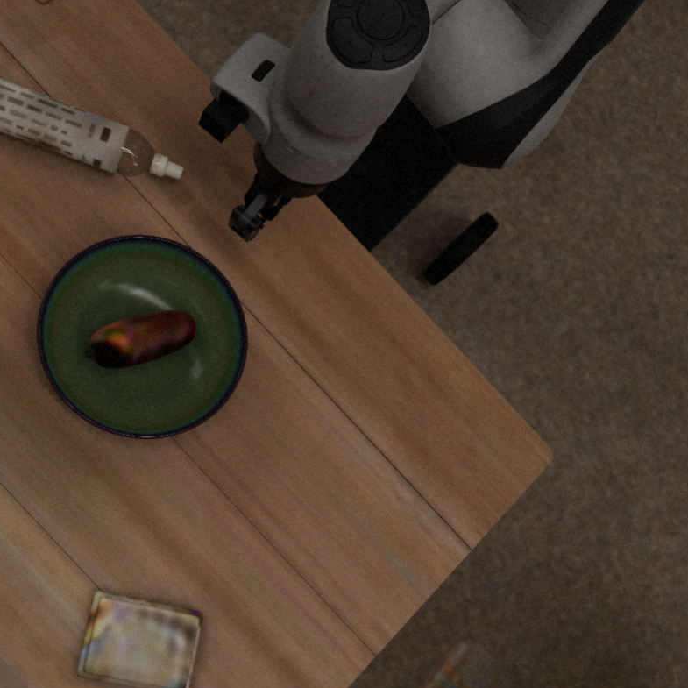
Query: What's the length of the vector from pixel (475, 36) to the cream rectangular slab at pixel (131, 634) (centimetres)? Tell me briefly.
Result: Looks like 59.3 centimeters.
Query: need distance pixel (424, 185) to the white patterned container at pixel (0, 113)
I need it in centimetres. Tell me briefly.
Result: 59.4 centimeters or so.
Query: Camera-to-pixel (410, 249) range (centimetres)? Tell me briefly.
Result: I'd estimate 163.5 centimeters.
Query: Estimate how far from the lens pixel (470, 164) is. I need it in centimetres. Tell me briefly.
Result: 77.5 centimeters.
